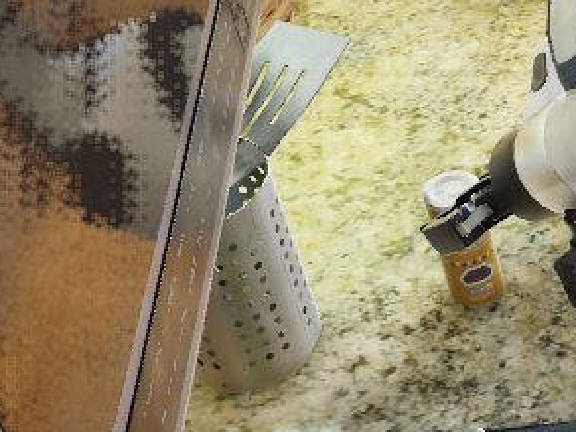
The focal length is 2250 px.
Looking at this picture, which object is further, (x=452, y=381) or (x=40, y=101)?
(x=452, y=381)

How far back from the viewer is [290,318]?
6.047 feet

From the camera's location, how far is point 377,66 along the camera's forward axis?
7.161 feet

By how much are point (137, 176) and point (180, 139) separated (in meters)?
0.088

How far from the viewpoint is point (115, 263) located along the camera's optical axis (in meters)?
0.955

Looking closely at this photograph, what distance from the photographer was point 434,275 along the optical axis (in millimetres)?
1922

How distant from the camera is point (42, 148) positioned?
0.882 meters

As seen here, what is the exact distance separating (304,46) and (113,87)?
2.870 feet

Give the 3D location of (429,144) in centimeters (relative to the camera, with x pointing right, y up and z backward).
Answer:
(12.9, 6.5, -206.5)

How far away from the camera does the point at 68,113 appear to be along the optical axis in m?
0.918

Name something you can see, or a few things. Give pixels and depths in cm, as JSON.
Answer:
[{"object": "gray slotted turner", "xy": [285, 46], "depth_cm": 185.9}]

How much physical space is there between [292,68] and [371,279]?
211 mm

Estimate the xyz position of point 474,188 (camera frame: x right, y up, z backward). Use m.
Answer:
(0.145, 0.022, -1.761)

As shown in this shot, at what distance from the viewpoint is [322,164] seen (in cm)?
208.2

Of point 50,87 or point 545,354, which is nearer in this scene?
point 50,87

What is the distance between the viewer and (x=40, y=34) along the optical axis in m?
0.897

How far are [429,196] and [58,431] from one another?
992 mm

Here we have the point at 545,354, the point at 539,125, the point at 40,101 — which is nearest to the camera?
the point at 40,101
